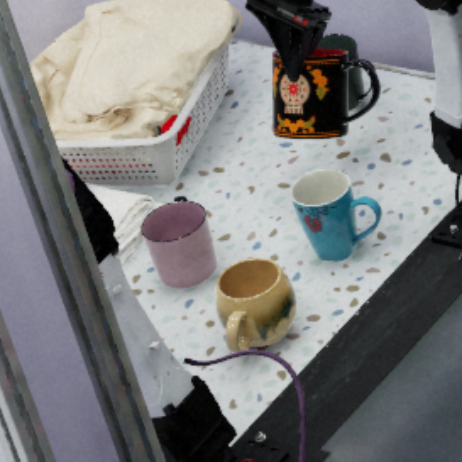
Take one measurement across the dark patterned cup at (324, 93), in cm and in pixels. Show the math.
True size ~ 14.8 cm
Opposite edges: (272, 93), (380, 93)
Apparent size = 380 - 272 = 108 px
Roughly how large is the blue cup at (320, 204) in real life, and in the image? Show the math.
True size ~ 11.6 cm
Opposite edges: (296, 181), (360, 241)
Apparent size = sqrt((360 - 296)**2 + (241 - 181)**2) = 88 px
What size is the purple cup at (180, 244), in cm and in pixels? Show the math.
True size ~ 11.9 cm
Opposite edges: (167, 203), (194, 285)
Apparent size = sqrt((194 - 167)**2 + (285 - 203)**2) = 86 px
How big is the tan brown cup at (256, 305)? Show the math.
True size ~ 11.5 cm
Opposite edges: (246, 258), (265, 344)
Apparent size = sqrt((265 - 246)**2 + (344 - 258)**2) = 88 px
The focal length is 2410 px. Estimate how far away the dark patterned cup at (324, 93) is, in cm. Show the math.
Distance from the camera = focal length * true size / apparent size = 2410 * 14.8 / 108 = 330.3 cm
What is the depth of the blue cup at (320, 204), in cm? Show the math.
Distance from the camera = focal length * true size / apparent size = 2410 * 11.6 / 88 = 317.7 cm
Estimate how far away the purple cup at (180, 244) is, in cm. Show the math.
Distance from the camera = focal length * true size / apparent size = 2410 * 11.9 / 86 = 333.5 cm
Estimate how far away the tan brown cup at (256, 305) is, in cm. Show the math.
Distance from the camera = focal length * true size / apparent size = 2410 * 11.5 / 88 = 314.9 cm
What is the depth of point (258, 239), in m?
3.274
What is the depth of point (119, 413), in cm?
222.0
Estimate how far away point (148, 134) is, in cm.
336.9
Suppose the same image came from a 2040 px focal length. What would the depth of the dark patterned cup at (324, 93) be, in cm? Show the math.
Distance from the camera = focal length * true size / apparent size = 2040 * 14.8 / 108 = 279.6 cm
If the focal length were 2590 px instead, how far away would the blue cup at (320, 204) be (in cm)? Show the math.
Distance from the camera = focal length * true size / apparent size = 2590 * 11.6 / 88 = 341.4 cm
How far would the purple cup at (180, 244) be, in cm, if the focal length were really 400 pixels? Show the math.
Distance from the camera = focal length * true size / apparent size = 400 * 11.9 / 86 = 55.3 cm
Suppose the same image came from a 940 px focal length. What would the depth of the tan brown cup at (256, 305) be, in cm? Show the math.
Distance from the camera = focal length * true size / apparent size = 940 * 11.5 / 88 = 122.8 cm
